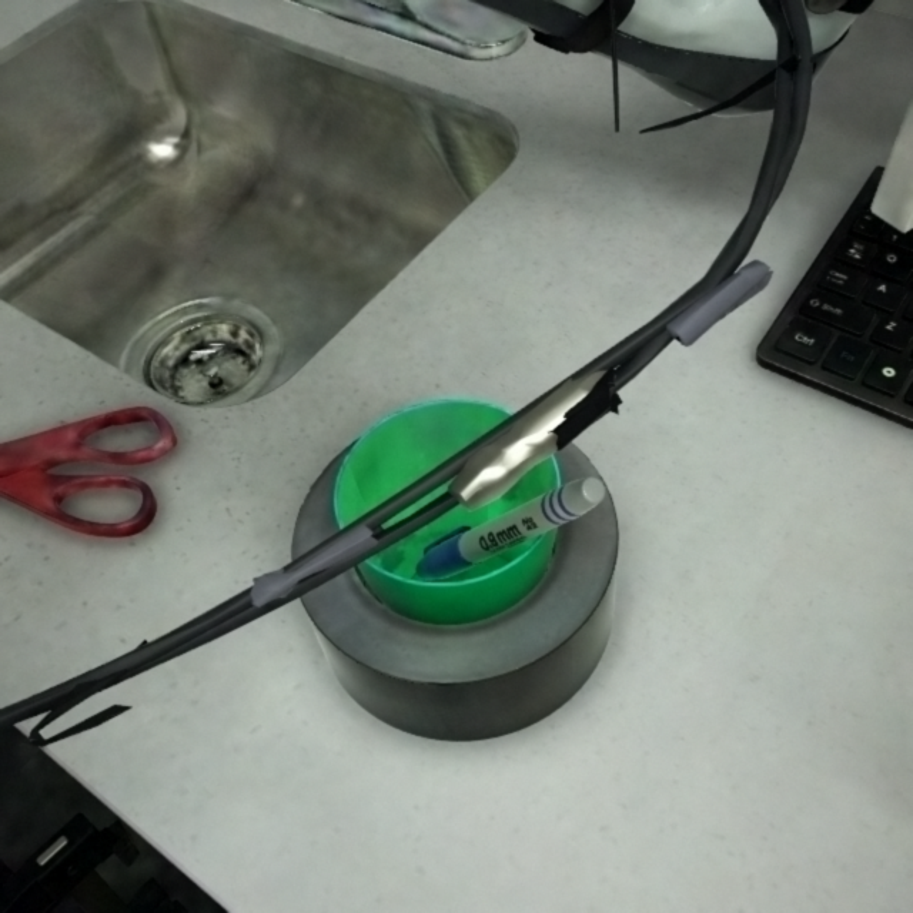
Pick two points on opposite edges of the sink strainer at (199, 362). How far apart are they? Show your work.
Actual span ≈ 7.9 cm
Edge pixels: (151, 379), (259, 343)
Apparent span = sqrt((259 - 151)^2 + (379 - 343)^2) = 114 px
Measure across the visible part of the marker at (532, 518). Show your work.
Actual span ≈ 1.1 cm
Edge pixels: (524, 503), (540, 534)
Apparent span = sqrt((540 - 524)^2 + (534 - 503)^2) = 35 px
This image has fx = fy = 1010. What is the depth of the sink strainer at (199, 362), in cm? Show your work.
Depth = focal length * actual span / apparent span = 1010 * 7.9 / 114 = 70.0 cm
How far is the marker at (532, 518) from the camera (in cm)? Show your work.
Depth = focal length * actual span / apparent span = 1010 * 1.1 / 35 = 31.7 cm
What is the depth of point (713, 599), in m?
0.40
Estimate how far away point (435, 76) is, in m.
0.63
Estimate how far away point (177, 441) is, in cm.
46.8
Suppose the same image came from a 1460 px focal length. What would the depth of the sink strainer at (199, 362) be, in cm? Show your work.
Depth = focal length * actual span / apparent span = 1460 * 7.9 / 114 = 101.2 cm
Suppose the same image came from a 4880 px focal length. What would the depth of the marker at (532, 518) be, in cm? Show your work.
Depth = focal length * actual span / apparent span = 4880 * 1.1 / 35 = 153.4 cm
